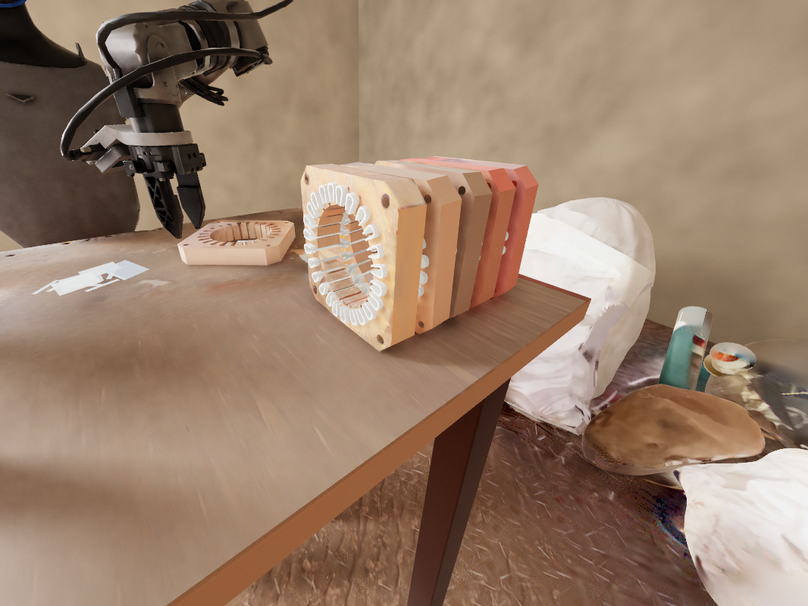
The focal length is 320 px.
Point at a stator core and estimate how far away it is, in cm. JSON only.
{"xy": [328, 186], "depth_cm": 24.0}
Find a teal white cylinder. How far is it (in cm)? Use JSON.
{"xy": [686, 349], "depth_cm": 122.5}
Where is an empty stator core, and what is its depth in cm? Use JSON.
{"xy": [274, 243], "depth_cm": 41.6}
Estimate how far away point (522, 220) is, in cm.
28.6
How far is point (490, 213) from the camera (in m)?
0.262
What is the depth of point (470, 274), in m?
0.270
